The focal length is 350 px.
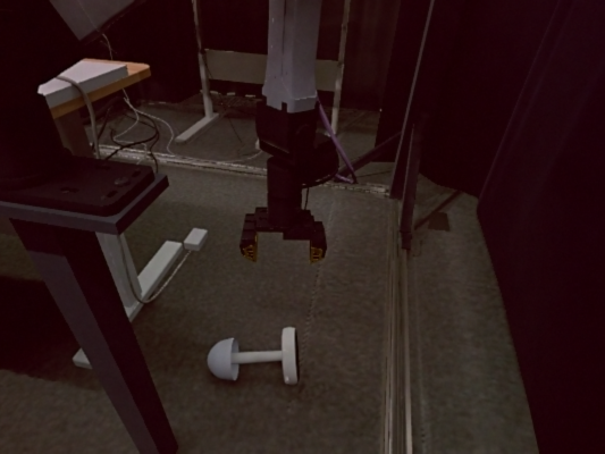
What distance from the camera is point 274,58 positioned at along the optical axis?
1.422 feet

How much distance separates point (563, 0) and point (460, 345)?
0.992m

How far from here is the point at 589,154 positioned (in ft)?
2.435

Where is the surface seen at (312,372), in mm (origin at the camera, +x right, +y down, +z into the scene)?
(23, 339, 812)

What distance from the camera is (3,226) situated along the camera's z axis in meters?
0.840

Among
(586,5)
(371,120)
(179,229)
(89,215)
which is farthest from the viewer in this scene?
(371,120)

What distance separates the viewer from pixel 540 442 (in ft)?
2.279

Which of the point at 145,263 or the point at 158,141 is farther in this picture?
the point at 158,141

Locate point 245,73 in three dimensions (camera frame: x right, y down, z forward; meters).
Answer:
(-0.310, -0.838, 1.893)

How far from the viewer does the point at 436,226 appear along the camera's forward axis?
1.308 m

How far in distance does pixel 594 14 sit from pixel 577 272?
2.014 feet

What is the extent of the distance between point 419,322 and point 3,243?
4.300 ft

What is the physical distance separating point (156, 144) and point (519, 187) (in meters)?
1.602

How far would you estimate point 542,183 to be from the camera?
91.0 centimetres

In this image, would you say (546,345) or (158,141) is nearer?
(546,345)

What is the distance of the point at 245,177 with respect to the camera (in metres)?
1.541

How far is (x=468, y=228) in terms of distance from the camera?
1.307 meters

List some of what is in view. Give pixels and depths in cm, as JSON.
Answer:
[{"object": "white desk lamp", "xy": [220, 367], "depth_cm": 74.0}]
